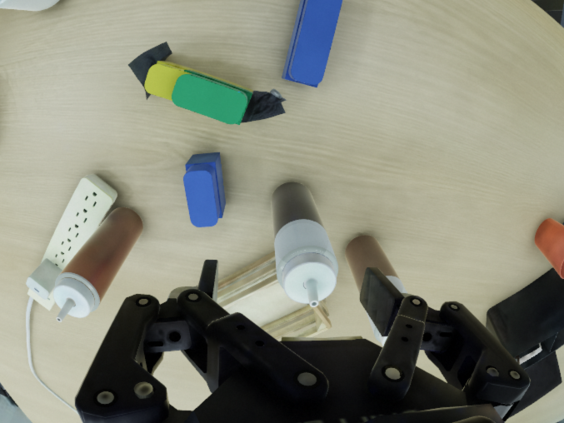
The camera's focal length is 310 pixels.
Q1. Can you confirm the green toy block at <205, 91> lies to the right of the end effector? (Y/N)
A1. N

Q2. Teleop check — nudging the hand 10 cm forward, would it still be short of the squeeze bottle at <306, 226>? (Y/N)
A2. N

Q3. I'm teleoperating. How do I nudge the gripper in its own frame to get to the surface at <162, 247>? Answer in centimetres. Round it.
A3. Left 13 cm, down 7 cm and forward 21 cm

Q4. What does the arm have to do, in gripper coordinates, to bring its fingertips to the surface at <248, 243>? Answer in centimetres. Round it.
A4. Left 2 cm, down 6 cm and forward 20 cm

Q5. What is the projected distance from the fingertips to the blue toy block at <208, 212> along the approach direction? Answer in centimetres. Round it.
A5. 14 cm

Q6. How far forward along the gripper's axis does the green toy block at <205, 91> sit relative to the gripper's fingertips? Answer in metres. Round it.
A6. 0.09 m

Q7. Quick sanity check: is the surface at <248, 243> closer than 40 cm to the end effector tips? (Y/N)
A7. Y

